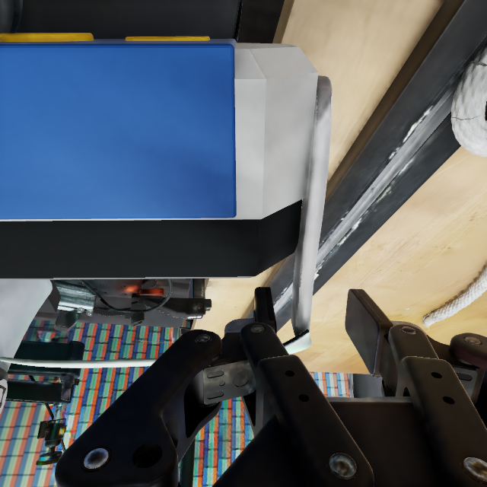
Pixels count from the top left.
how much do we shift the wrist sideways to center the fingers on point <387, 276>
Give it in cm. It comes to 16.2 cm right.
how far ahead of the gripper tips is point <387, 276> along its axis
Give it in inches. I'd say 11.2 in.
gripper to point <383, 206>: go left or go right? Should be right.
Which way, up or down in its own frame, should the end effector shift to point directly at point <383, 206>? Go up.
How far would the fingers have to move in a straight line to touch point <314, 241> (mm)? Close to 30 mm.
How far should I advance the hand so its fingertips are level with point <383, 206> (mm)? About 154 mm.
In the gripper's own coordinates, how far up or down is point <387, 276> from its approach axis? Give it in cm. The gripper should go 9.9 cm down.
